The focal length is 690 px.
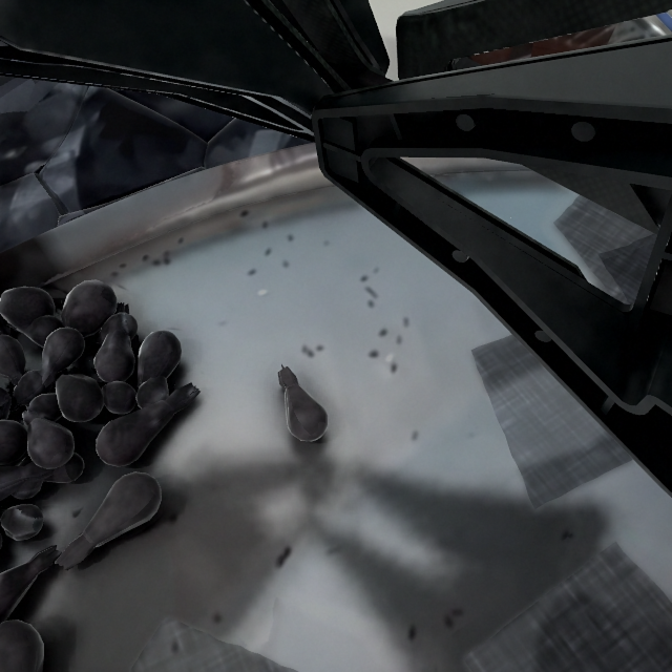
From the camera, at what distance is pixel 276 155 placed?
9.40 inches

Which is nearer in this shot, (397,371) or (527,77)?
(527,77)

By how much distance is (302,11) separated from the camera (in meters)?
0.113

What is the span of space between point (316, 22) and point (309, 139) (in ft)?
0.099

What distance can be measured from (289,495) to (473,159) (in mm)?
147

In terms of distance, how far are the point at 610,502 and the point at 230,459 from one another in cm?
10.5

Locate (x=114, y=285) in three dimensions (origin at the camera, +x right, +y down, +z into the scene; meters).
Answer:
(-0.072, -0.017, 0.225)

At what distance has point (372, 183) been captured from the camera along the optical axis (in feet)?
0.395

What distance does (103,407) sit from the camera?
0.652 ft

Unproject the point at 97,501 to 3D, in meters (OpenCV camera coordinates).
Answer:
(-0.064, 0.044, 0.183)

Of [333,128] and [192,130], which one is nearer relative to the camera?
[333,128]

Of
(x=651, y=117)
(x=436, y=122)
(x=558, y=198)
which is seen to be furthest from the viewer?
(x=558, y=198)

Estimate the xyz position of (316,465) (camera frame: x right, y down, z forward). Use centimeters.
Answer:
(-0.5, 3.6, 19.1)

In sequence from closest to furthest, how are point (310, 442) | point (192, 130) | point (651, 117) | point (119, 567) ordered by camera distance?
point (651, 117), point (119, 567), point (310, 442), point (192, 130)

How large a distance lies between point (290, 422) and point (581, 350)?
10.1cm

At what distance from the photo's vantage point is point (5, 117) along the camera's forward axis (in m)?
0.431

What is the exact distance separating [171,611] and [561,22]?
0.152m

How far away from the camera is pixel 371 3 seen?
610mm

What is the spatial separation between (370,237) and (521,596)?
0.412 ft

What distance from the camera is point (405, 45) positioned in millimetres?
130

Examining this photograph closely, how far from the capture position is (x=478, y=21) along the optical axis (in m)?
0.118

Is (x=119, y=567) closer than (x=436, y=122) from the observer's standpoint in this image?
No

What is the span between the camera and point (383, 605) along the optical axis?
171 mm
